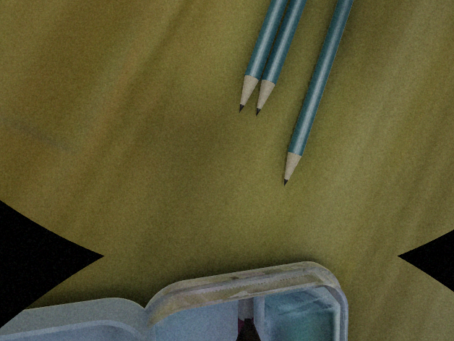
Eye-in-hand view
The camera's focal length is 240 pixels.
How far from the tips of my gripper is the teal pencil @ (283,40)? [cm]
approx 13.1 centimeters

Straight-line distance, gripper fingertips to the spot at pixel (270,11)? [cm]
I estimate 14.3 centimeters.

